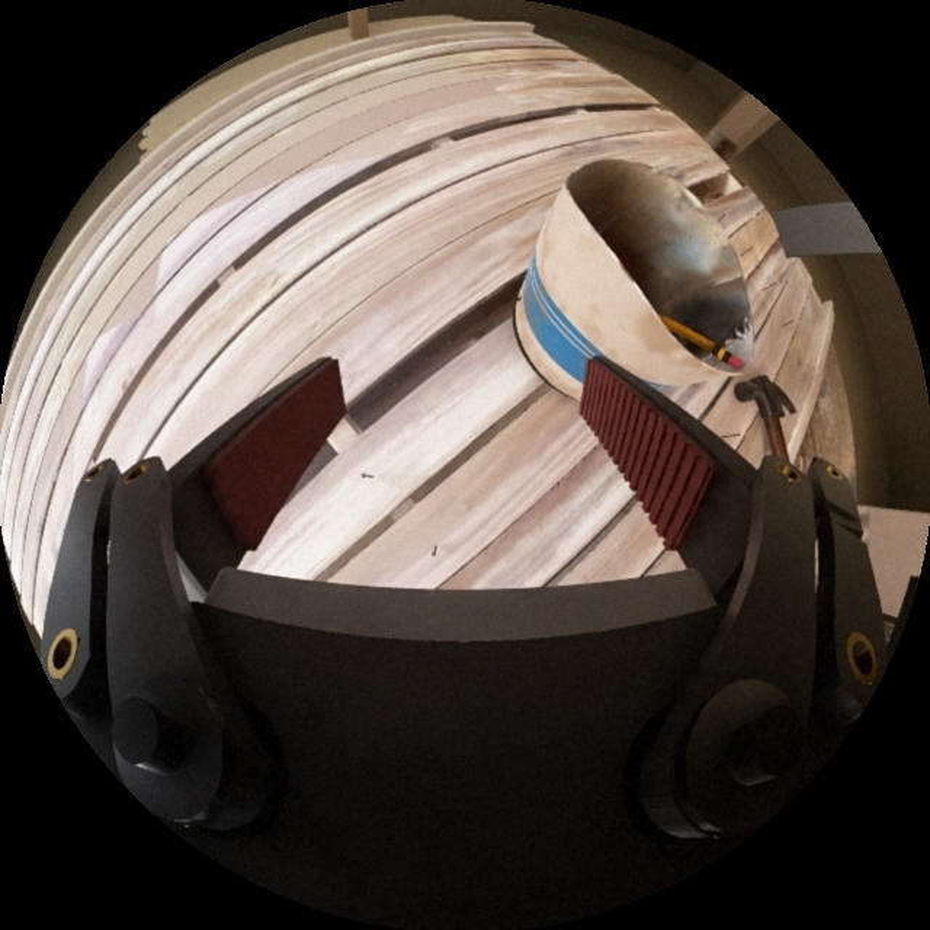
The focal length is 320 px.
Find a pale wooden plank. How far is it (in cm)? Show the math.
Pixel: (423, 535)
Endpoints: (443, 480), (494, 539)
Size in the image = sqrt((494 - 443)**2 + (539 - 480)**2) = 78 px
Physical size ~ 6.9 cm
Distance from the camera = focal length * physical size / size in the image = 320 * 6.9 / 78 = 28.3 cm
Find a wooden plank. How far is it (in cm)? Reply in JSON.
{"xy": [326, 291], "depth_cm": 25.7}
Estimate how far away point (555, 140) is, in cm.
27.9
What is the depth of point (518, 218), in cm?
27.7
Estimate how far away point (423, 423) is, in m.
0.272
